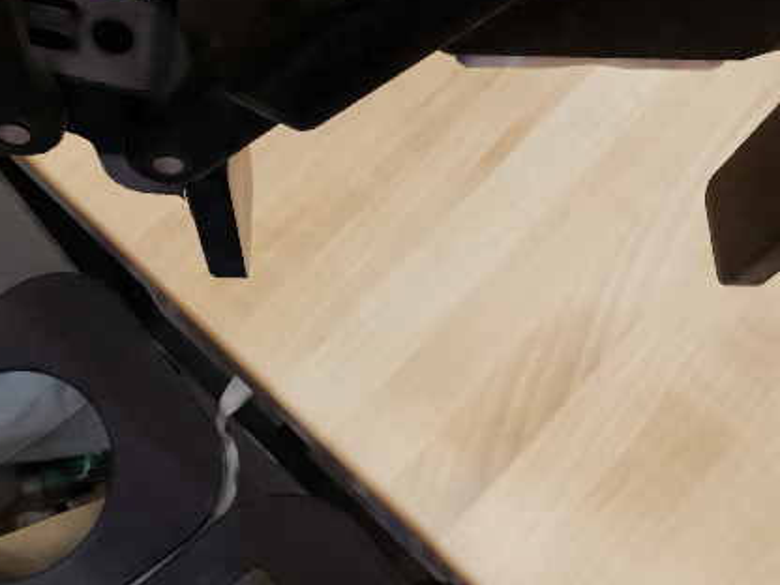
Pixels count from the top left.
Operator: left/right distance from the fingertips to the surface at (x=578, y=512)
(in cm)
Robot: Best guess: 6.4 cm to the right.
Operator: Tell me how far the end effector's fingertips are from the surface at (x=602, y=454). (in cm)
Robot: Distance is 16.0 cm.
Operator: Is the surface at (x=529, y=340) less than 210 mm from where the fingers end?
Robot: Yes
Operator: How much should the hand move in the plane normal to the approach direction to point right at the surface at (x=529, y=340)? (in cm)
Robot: Shift 5.1 cm to the right and 3.4 cm up.
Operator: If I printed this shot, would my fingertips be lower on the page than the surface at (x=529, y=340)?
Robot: No.
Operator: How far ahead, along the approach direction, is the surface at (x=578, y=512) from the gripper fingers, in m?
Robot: That'd be 0.144 m.
